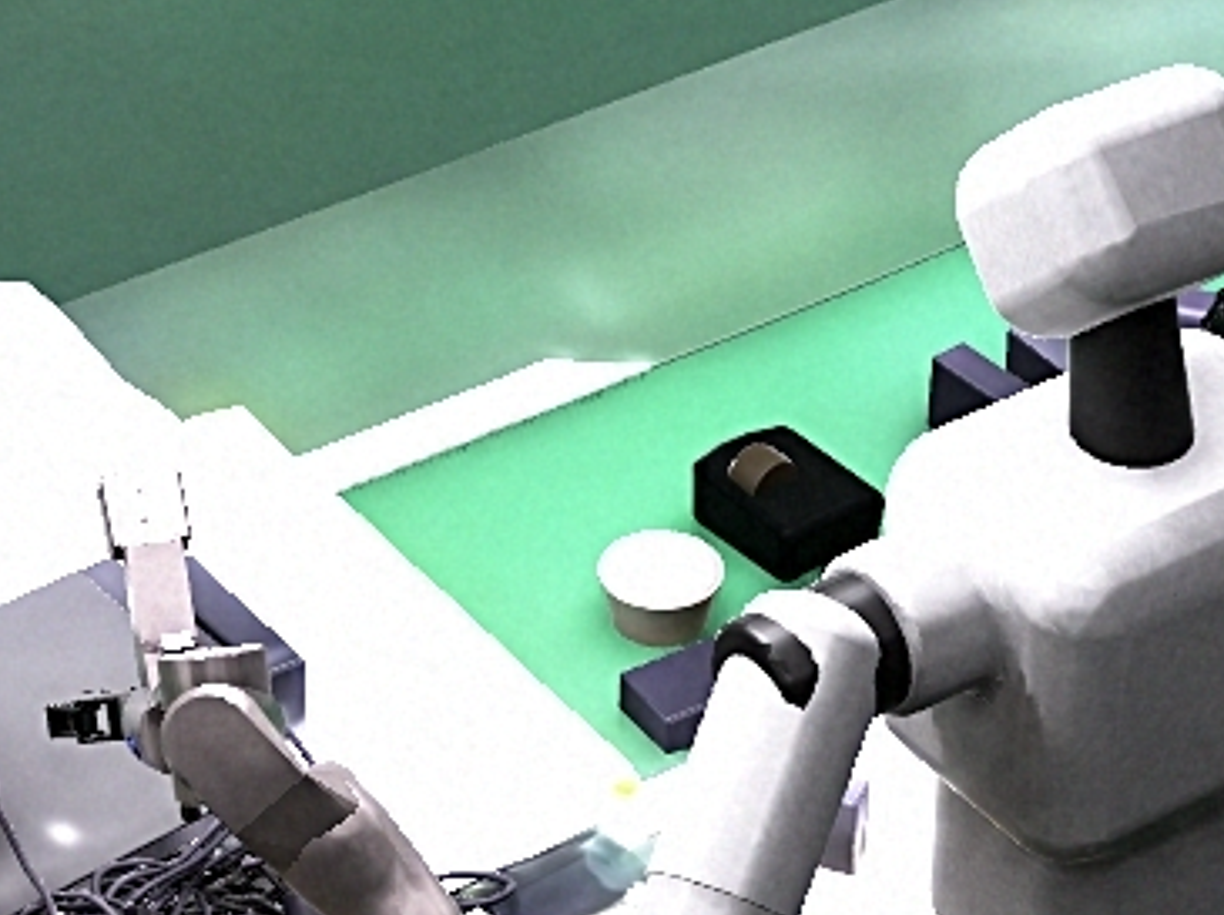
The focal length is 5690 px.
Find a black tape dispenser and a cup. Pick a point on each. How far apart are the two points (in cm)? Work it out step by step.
Black tape dispenser: at (772, 507), depth ≈ 397.7 cm
Cup: at (648, 568), depth ≈ 393.0 cm
Offset across the image ≈ 9.3 cm
Depth offset = 397.7 − 393.0 = 4.7 cm
Distance = √(offset across the image² + depth offset²) = √(9.3² + 4.7²) = 10.4 cm
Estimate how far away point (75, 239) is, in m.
5.451
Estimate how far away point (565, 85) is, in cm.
573.0
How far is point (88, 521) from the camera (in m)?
3.906
